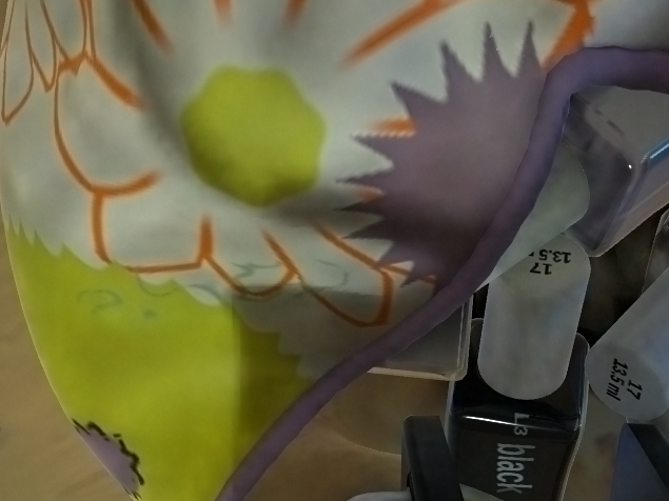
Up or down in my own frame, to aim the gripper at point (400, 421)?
down

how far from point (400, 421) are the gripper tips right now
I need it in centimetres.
8.1 centimetres

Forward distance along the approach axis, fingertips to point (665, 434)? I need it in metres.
0.009 metres

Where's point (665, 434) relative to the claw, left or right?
right

